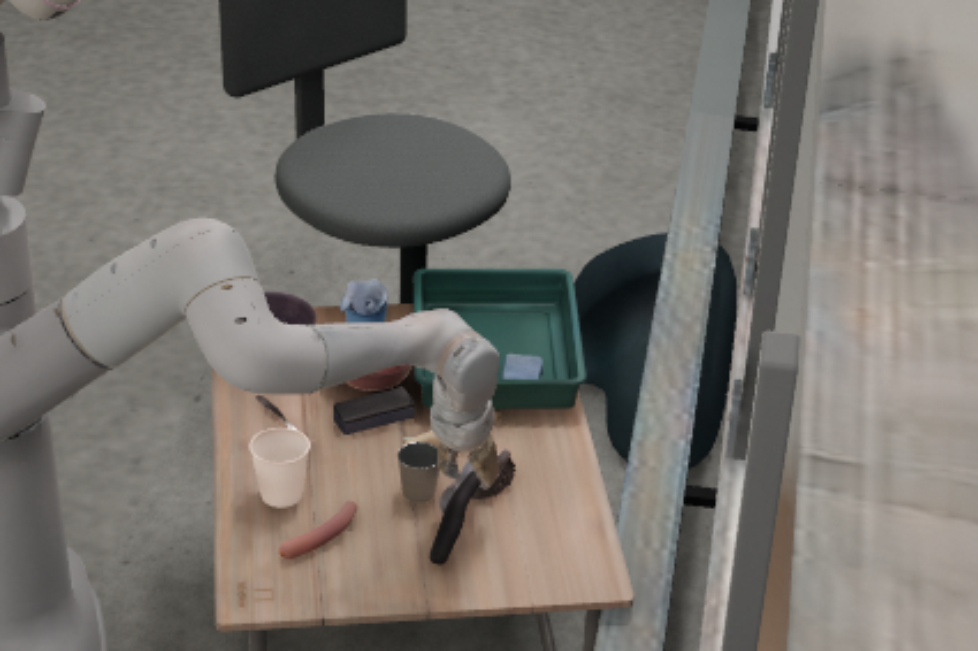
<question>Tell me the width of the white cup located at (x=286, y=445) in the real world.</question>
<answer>0.07 m</answer>
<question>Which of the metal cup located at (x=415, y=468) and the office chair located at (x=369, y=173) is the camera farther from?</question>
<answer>The office chair</answer>
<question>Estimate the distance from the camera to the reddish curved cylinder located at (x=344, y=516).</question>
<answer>2.95 m</answer>
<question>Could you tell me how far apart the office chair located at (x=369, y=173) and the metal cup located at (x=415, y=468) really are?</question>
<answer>0.89 m</answer>
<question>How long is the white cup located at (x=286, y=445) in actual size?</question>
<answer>0.12 m</answer>
